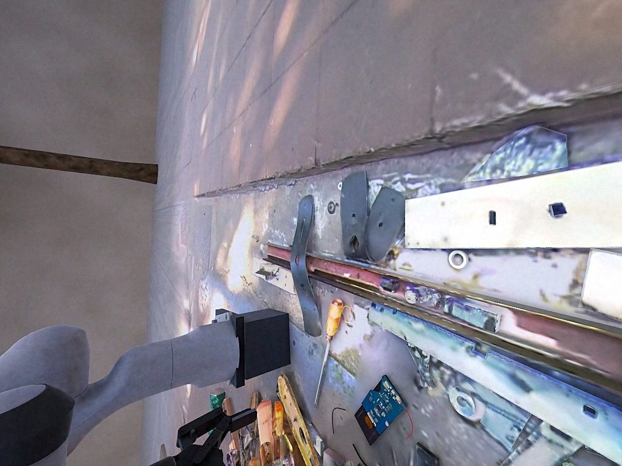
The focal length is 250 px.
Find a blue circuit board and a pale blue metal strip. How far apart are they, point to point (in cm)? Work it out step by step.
Blue circuit board: at (385, 398), depth ≈ 45.6 cm
Pale blue metal strip: at (530, 397), depth ≈ 28.8 cm
Offset across the image ≈ 18.2 cm
Depth offset = 45.6 - 28.8 = 16.8 cm
Total distance = √(offset across the image² + depth offset²) = √(18.2² + 16.8²) = 24.8 cm
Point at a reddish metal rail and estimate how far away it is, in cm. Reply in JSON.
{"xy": [575, 337], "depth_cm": 27.0}
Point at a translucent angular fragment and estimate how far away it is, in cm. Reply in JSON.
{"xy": [531, 150], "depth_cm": 29.8}
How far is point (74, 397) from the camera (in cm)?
48.1
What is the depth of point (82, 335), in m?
0.505
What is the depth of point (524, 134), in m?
0.308
